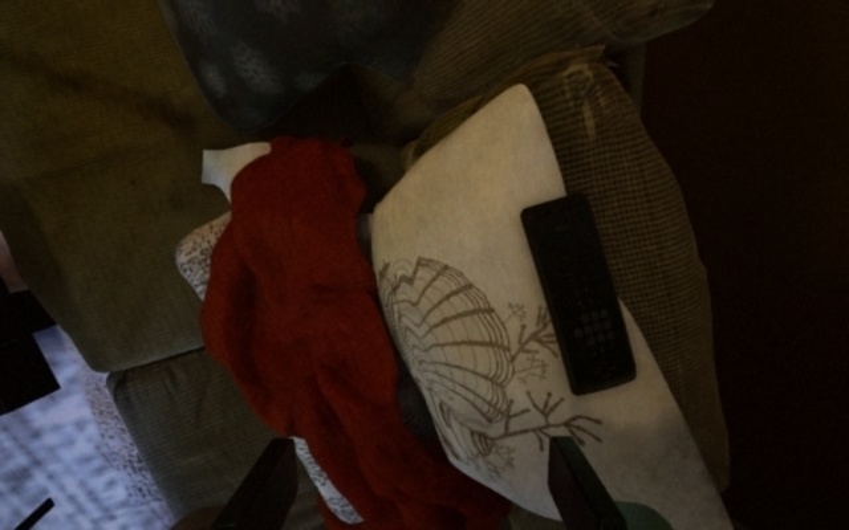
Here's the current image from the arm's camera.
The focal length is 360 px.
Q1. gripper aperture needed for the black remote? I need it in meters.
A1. ~0.053 m

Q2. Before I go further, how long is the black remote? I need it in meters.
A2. ~0.155 m

